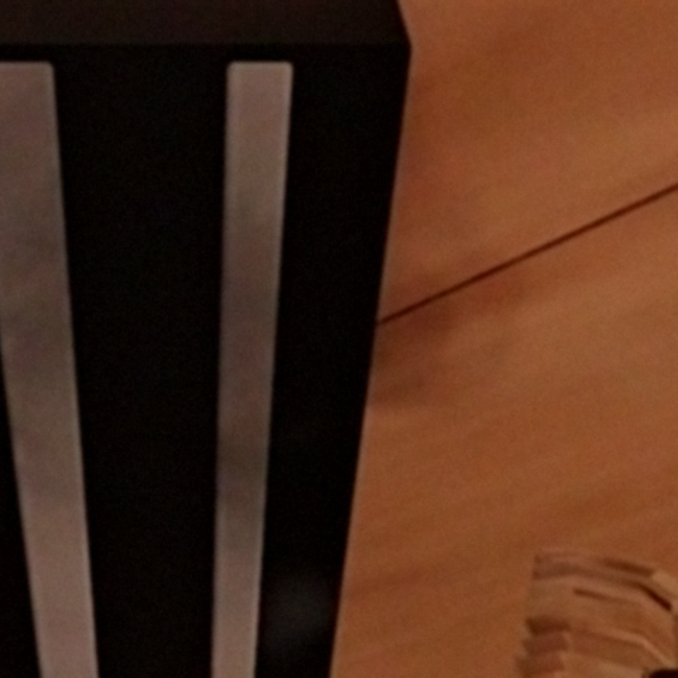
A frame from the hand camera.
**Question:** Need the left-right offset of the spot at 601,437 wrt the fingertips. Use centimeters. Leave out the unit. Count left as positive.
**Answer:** -7.0

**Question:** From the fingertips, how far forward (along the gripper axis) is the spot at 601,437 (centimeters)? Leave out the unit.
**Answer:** 2.6

